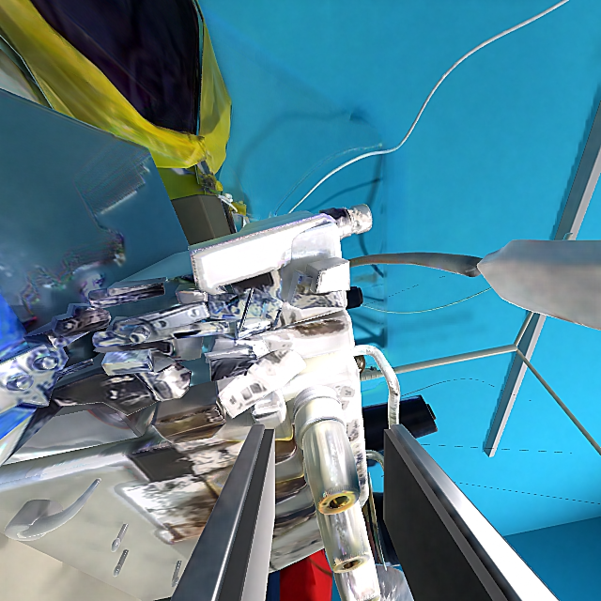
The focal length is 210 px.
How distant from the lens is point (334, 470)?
0.064 meters

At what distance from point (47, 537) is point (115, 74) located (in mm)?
337

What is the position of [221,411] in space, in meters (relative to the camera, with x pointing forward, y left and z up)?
(0.078, 0.029, -0.041)

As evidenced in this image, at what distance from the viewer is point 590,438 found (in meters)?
0.390

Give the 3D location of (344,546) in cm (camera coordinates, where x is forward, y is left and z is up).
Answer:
(7.0, -1.4, -8.1)

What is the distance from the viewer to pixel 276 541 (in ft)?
0.439

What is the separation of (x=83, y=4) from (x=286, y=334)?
30.4cm

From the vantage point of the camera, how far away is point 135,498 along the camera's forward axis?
9.7 cm

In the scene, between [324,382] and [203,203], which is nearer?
[324,382]

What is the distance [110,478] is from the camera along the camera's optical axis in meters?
0.089

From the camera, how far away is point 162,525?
111 millimetres

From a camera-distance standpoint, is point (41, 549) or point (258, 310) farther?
point (41, 549)

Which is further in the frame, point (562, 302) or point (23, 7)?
point (23, 7)

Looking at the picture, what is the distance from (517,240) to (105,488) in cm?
18.2

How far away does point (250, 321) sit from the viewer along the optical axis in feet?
0.277

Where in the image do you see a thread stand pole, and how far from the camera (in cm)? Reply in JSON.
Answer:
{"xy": [404, 368], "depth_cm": 48.8}

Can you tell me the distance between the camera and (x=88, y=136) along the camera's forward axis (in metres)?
0.099

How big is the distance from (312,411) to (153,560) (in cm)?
15.5
